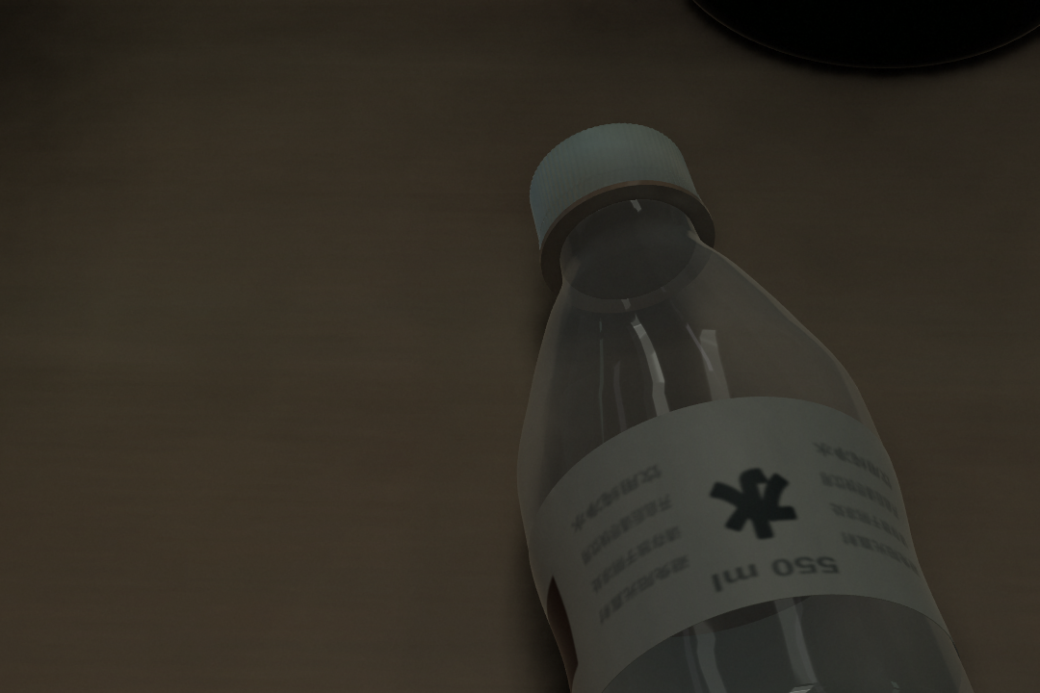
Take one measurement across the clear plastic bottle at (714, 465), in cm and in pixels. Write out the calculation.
Actual size ≈ 5.7 cm
Endpoints: (524, 533), (868, 411)
Size in the image = √((868 − 524)² + (533 − 411)²) = 365 px
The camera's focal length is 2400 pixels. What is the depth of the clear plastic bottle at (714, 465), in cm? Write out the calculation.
Depth = focal length × actual size ÷ size in the image = 2400 × 5.7 ÷ 365 = 37.5 cm
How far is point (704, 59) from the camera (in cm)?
51.1
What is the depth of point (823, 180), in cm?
48.4
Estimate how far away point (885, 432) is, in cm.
43.8
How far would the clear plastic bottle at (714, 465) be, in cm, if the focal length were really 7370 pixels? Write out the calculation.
Depth = focal length × actual size ÷ size in the image = 7370 × 5.7 ÷ 365 = 115.1 cm
